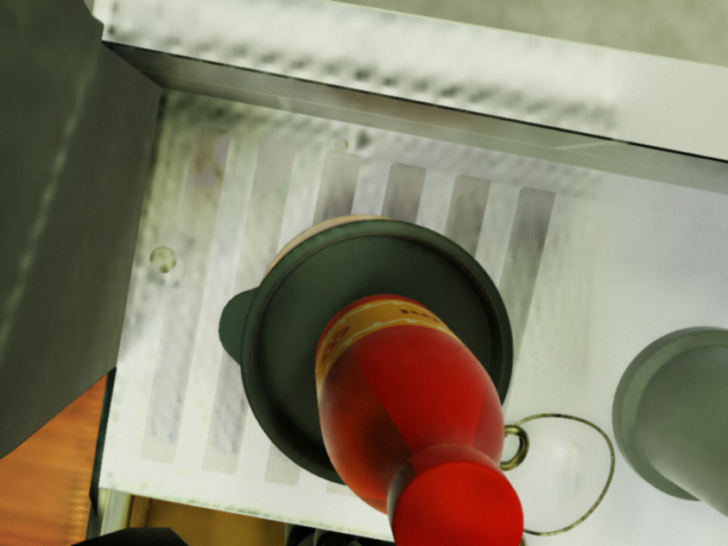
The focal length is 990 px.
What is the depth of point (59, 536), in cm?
29.3
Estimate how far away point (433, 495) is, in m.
0.125
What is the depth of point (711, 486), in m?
0.236
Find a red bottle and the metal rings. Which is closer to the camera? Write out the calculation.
Red bottle: at (400, 427), depth ≈ 14.7 cm
Metal rings: at (520, 453), depth ≈ 28.4 cm
Compare the depths: 14.7 < 28.4
Answer: red bottle
